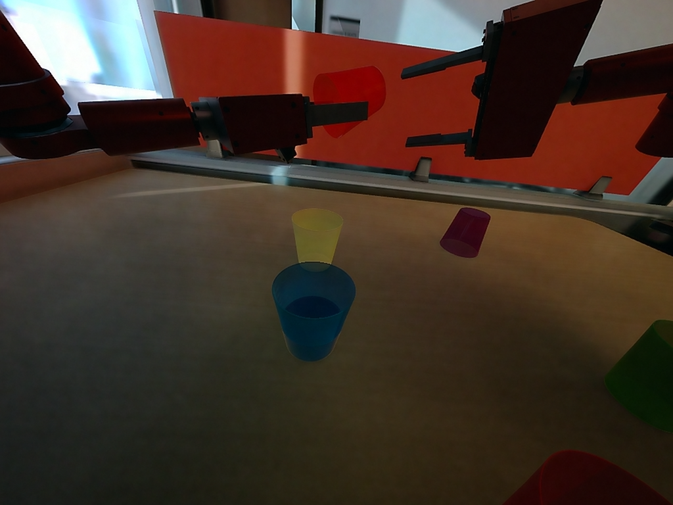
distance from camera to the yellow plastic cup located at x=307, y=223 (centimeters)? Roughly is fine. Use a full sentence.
Measured from the camera, the yellow plastic cup located at x=307, y=223 is 36 cm away.

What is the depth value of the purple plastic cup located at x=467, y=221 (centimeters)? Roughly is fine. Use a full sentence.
The range from the camera to the purple plastic cup located at x=467, y=221 is 41 cm.

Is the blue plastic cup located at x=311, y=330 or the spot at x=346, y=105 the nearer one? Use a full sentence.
Looking at the blue plastic cup located at x=311, y=330 and the spot at x=346, y=105, what sits nearer the lens is the blue plastic cup located at x=311, y=330.

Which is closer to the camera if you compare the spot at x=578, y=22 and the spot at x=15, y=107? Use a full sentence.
Looking at the spot at x=578, y=22 and the spot at x=15, y=107, what sits nearer the lens is the spot at x=15, y=107.

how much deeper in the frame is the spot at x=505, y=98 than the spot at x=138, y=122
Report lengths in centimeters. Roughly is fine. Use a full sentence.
The front-to-back separation from the spot at x=138, y=122 back to the spot at x=505, y=98 is 8 cm.

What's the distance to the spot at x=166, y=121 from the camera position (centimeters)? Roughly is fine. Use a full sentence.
Along the camera's viewing axis, the spot at x=166, y=121 is 20 cm out.

